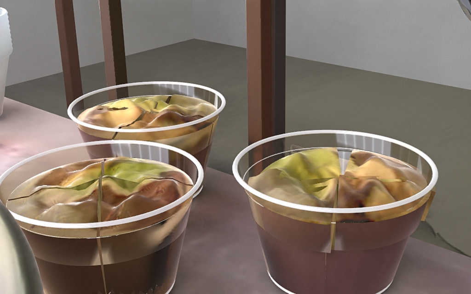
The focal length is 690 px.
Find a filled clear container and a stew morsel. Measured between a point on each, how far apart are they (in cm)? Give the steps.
Filled clear container: pixel (247, 166), depth: about 52.3 cm
Stew morsel: pixel (145, 168), depth: about 51.9 cm
Offset in the image plane: about 7.7 cm
Depth offset = 52.3 - 51.9 = 0.4 cm
Distance = sqrt(offset in the image plane^2 + depth offset^2) = sqrt(7.7^2 + 0.4^2) = 7.7 cm
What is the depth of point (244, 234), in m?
0.584
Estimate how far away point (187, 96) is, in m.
0.688
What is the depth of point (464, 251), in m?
1.961
